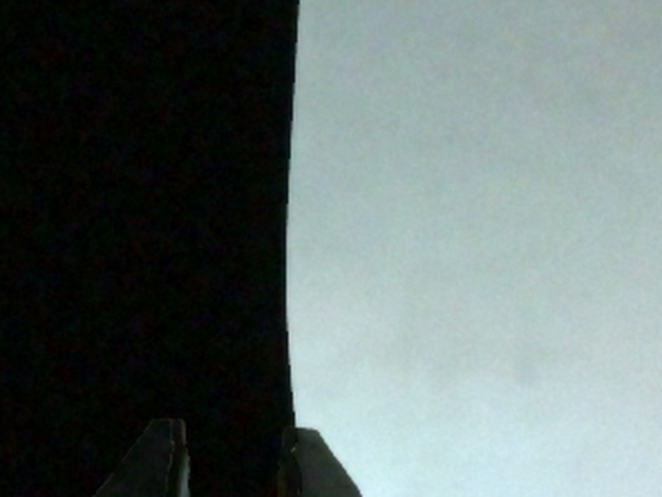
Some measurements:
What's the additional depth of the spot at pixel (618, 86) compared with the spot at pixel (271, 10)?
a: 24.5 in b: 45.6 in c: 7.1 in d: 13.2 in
c
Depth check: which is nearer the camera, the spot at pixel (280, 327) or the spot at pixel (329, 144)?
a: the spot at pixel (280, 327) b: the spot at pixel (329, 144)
a
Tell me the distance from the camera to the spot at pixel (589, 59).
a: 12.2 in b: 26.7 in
a
